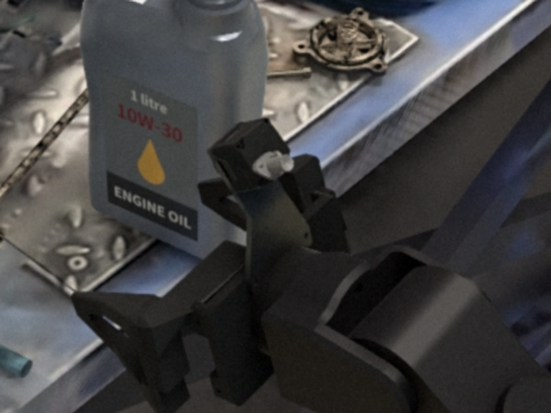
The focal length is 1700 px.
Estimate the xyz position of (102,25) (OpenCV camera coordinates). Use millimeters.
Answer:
(-104, -109, 1024)

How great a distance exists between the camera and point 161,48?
1010 mm

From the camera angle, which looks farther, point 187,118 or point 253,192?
point 187,118

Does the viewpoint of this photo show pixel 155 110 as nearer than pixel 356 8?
Yes

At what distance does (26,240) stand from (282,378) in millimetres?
369

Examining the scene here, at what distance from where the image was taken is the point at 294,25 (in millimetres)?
1299

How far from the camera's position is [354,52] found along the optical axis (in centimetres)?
126.8

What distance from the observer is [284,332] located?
2.601 ft

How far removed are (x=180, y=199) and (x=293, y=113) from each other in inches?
6.70

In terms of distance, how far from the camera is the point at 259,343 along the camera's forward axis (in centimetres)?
83.2

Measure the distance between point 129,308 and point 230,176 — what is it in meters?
0.08

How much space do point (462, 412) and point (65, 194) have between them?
0.48 meters

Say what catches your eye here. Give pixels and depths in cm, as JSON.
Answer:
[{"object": "round metal cover", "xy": [362, 48], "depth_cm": 127.1}]

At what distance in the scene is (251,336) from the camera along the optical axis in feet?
2.73

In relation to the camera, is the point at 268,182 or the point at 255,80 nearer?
the point at 268,182

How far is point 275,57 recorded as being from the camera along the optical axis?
1.27 metres

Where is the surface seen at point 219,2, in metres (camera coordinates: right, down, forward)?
(-0.032, -0.117, 0.977)

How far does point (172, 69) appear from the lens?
101.6 cm
